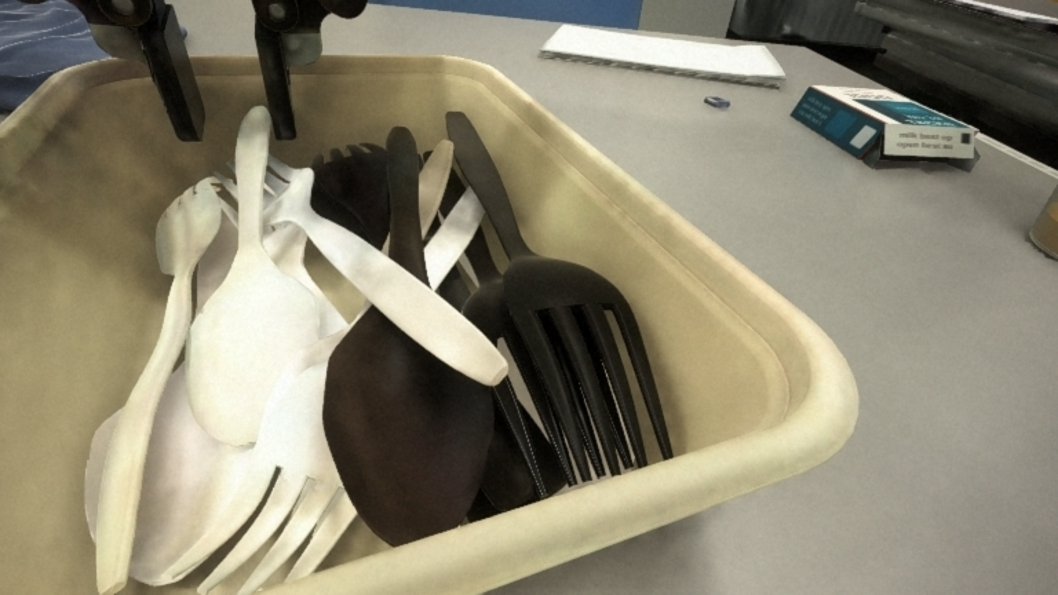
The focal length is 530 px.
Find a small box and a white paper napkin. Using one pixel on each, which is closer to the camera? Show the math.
Small box: pixel (905, 124), depth: about 31.2 cm
White paper napkin: pixel (562, 43), depth: about 49.7 cm
Compare the depths: 31.2 < 49.7
Closer to the camera: small box
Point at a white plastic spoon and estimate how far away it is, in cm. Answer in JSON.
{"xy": [269, 336], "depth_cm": 12.5}
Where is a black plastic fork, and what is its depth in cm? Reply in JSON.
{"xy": [564, 287], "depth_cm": 12.0}
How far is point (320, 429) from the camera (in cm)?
10.9
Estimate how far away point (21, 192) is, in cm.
12.4
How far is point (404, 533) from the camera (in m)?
0.08
